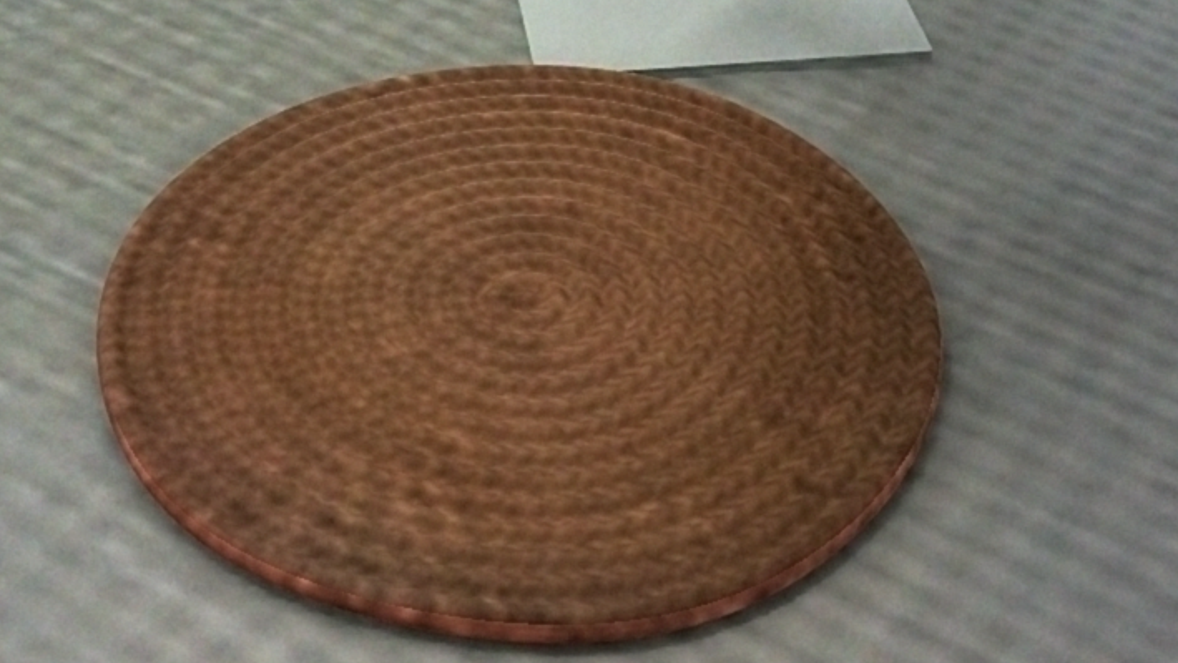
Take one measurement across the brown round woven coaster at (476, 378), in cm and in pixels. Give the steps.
True span ≈ 15.5 cm
Opposite edges: (96, 353), (942, 353)
Apparent span = 942 - 96 = 846 px
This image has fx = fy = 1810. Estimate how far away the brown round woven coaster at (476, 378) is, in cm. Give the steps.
Distance from the camera = focal length × true span / apparent span = 1810 × 15.5 / 846 = 33.2 cm
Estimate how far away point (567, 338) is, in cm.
33.7
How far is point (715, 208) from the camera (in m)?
0.366
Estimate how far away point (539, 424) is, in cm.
32.1
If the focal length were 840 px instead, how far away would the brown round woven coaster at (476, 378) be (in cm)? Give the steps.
Distance from the camera = focal length × true span / apparent span = 840 × 15.5 / 846 = 15.4 cm
